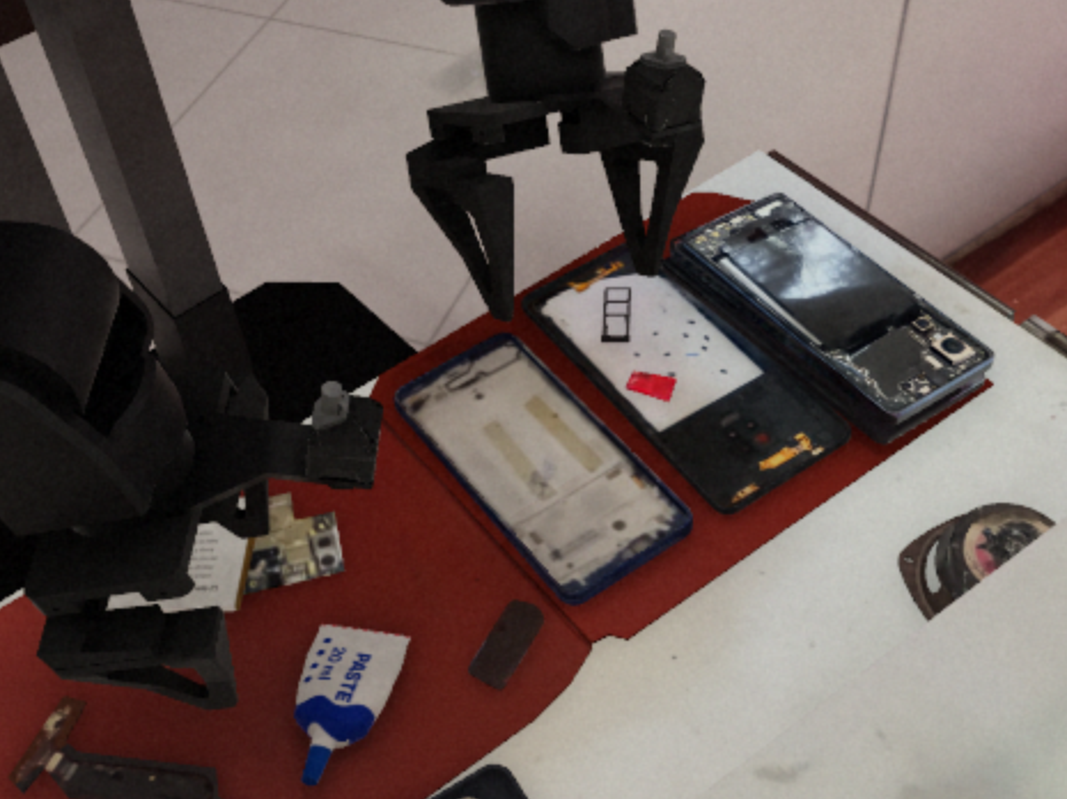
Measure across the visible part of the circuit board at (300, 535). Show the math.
Actual size: about 4.0 cm
Opposite edges: (255, 546), (336, 528)
Size in the image = sqrt((336 - 255)^2 + (546 - 528)^2) = 83 px
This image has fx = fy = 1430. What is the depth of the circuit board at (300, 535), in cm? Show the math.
Distance = focal length * actual size / size in the image = 1430 * 4.0 / 83 = 68.9 cm
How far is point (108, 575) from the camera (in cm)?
52.0
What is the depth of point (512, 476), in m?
0.707
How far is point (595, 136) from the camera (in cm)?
65.3
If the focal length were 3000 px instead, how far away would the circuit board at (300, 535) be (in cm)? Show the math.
Distance = focal length * actual size / size in the image = 3000 * 4.0 / 83 = 144.6 cm
